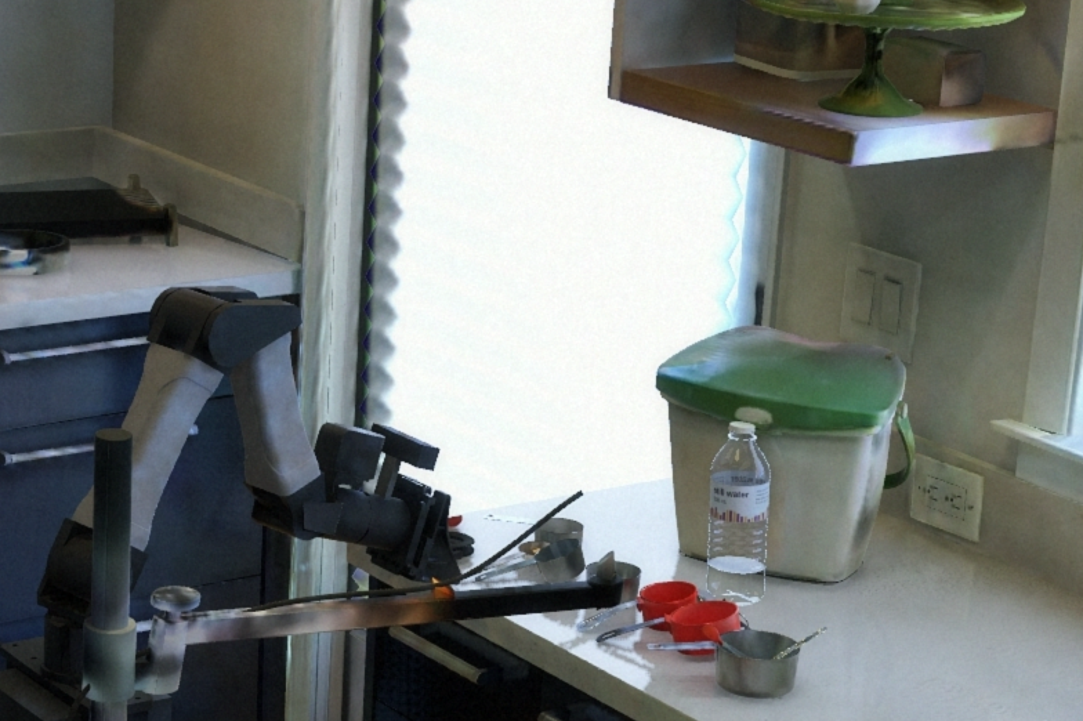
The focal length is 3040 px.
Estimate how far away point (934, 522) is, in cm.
360.6
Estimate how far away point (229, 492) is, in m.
4.777
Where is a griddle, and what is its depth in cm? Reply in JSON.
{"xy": [72, 212], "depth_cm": 485.8}
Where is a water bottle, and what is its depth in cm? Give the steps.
Pixel: (728, 497)
Opposite edges: (708, 516), (767, 519)
Size in the image = √((767 - 708)² + (519 - 516)²) = 59 px
Actual size ≈ 6.4 cm
Distance = focal length × actual size / size in the image = 3040 × 6.4 / 59 = 329.8 cm
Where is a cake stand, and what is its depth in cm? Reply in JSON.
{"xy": [977, 7], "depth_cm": 329.8}
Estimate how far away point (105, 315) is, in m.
4.524
